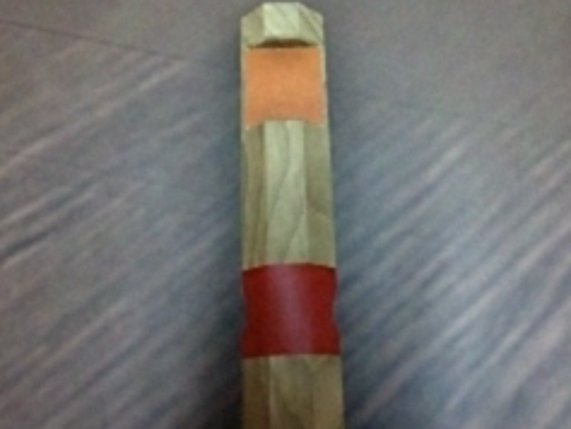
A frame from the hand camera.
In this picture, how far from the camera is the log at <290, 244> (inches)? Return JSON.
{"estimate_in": 5.2}

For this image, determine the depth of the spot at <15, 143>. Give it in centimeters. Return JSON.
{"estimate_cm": 16.4}

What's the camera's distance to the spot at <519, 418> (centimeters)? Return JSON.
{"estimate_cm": 14.2}

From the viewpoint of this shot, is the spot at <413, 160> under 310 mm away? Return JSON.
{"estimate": true}

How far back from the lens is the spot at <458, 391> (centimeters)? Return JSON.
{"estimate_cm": 14.4}

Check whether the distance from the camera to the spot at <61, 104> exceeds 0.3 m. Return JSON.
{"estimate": false}

